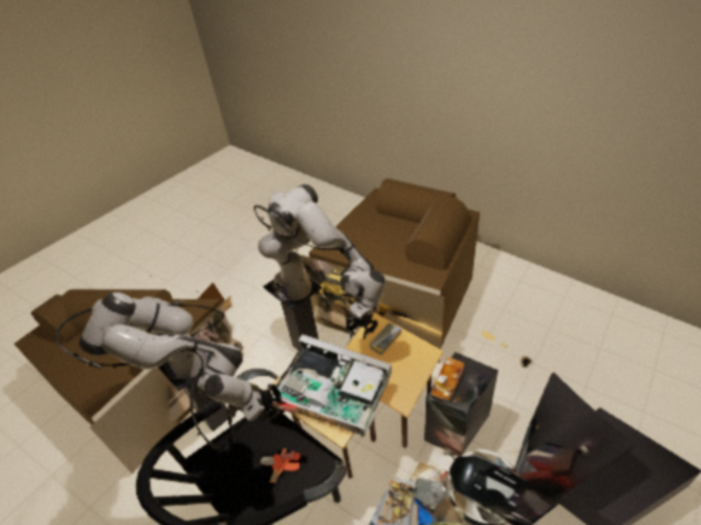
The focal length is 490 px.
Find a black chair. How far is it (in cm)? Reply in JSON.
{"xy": [239, 500], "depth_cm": 186.0}
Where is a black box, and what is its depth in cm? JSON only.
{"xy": [449, 434], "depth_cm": 224.1}
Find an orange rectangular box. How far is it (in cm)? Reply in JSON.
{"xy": [456, 368], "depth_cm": 219.5}
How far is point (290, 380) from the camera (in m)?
2.06
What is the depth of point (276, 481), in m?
1.91
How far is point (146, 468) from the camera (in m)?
1.66
